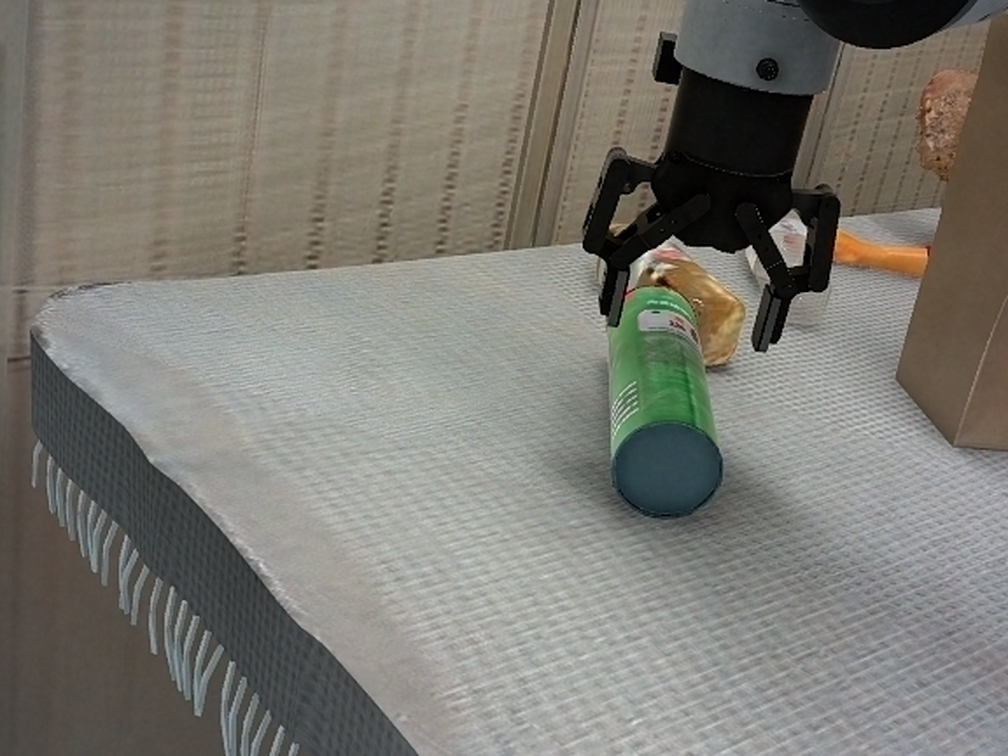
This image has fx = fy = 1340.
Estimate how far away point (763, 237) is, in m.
0.77
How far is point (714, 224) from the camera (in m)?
0.77
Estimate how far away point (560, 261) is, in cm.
112.4
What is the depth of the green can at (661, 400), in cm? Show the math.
Real span ≈ 6.1 cm
Edge pixels: (610, 410), (708, 392)
Apparent span = sqrt((708 - 610)^2 + (410 - 392)^2) = 100 px
Depth = focal length * real span / apparent span = 1340 * 6.1 / 100 = 81.7 cm
